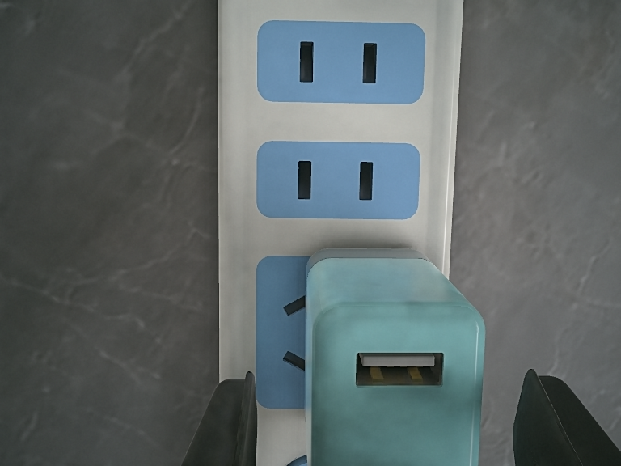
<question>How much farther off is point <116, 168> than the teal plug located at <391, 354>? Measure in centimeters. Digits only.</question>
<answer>6.6</answer>
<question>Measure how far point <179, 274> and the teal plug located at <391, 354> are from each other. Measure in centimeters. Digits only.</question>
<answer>8.5</answer>
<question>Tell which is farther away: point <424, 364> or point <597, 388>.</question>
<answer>point <597, 388></answer>
